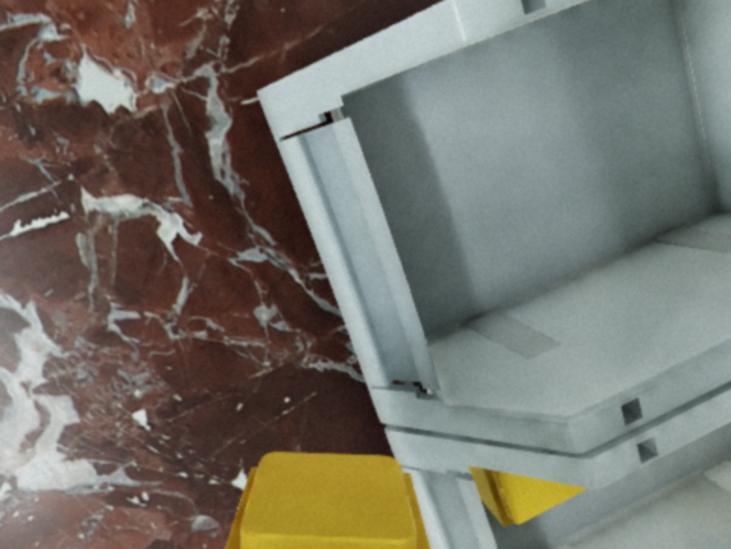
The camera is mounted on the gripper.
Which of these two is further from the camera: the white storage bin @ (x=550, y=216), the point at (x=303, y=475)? the white storage bin @ (x=550, y=216)
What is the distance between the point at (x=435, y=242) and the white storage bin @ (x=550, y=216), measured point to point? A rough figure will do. 5 cm
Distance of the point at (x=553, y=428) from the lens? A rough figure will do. 15 cm
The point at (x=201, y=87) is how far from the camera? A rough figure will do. 18 cm
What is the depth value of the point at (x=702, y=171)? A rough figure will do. 24 cm
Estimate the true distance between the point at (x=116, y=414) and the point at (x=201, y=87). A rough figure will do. 12 cm
